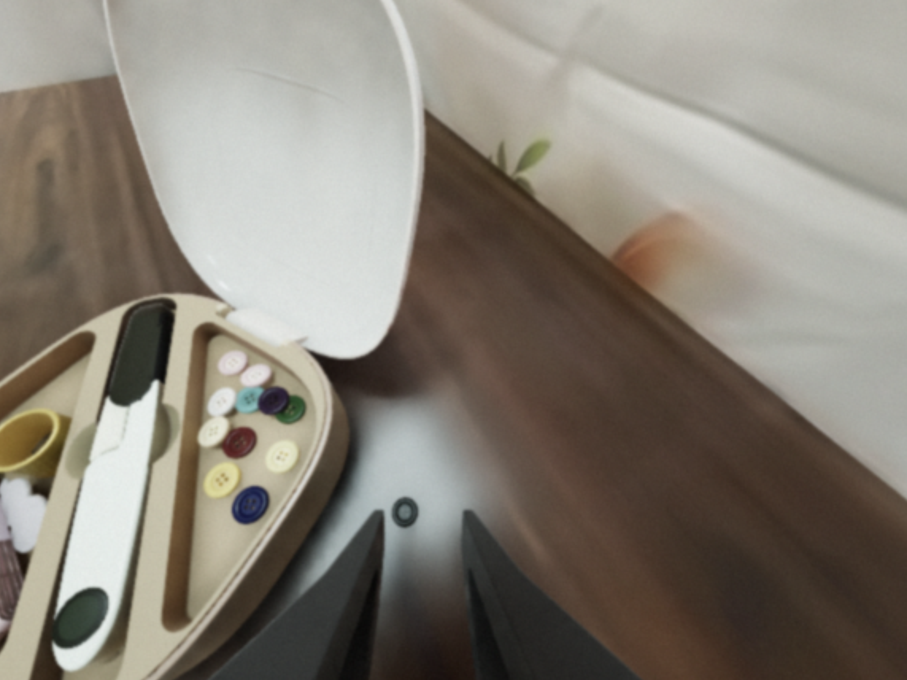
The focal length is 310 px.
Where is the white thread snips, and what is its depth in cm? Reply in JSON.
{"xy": [107, 618], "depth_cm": 7.8}
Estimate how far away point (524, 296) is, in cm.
19.4
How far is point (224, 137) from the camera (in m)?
0.116
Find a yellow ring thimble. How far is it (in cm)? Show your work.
Pixel: (10, 448)
Opposite edges: (15, 473), (34, 408)
Size in the image = sqrt((34 - 15)^2 + (473 - 408)^2) = 68 px
Actual size: about 2.0 cm
Depth = focal length * actual size / size in the image = 310 * 2.0 / 68 = 9.1 cm
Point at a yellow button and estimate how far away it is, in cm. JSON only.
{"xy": [221, 471], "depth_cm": 10.4}
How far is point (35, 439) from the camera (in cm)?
10.7
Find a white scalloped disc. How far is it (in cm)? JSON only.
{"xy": [21, 507], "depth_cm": 9.4}
